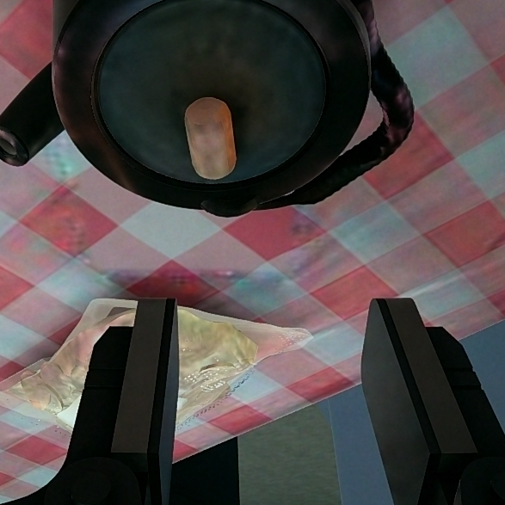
What's the lateral misalignment of the spot at pixel (x=94, y=157) relative to the jaws in metres? 0.045 left
